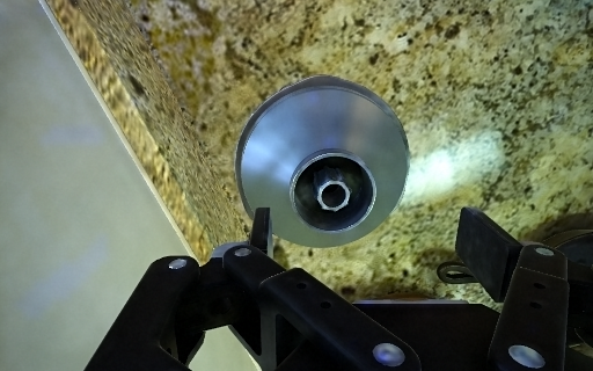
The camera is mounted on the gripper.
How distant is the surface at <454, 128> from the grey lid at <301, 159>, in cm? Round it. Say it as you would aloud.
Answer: twenty-three centimetres
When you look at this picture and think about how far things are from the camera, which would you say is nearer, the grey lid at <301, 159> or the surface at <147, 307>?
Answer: the surface at <147, 307>
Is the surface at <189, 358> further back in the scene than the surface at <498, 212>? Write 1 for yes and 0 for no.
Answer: 0
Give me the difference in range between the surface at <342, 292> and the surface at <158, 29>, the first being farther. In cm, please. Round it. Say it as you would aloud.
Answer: eleven centimetres
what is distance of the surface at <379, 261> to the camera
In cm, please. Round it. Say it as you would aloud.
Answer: forty-six centimetres
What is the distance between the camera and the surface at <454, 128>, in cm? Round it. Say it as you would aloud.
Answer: forty centimetres
